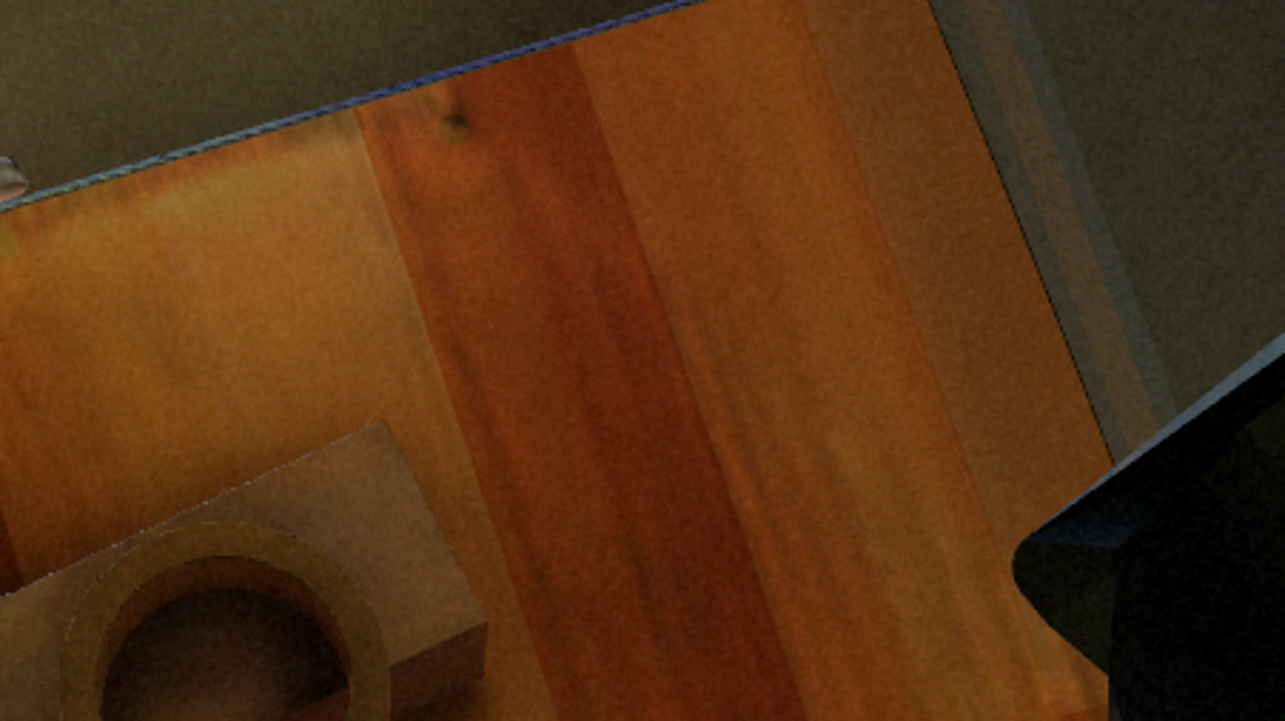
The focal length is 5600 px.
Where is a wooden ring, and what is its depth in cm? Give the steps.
Pixel: (240, 565)
Opposite edges: (59, 695), (389, 695)
Size in pixels = 389 - 59 = 330 px
Actual size ≈ 3.9 cm
Distance from the camera = focal length * actual size / size in pixels = 5600 * 3.9 / 330 = 66.2 cm
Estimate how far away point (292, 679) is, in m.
0.684
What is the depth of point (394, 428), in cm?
72.4
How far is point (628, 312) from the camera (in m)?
0.729
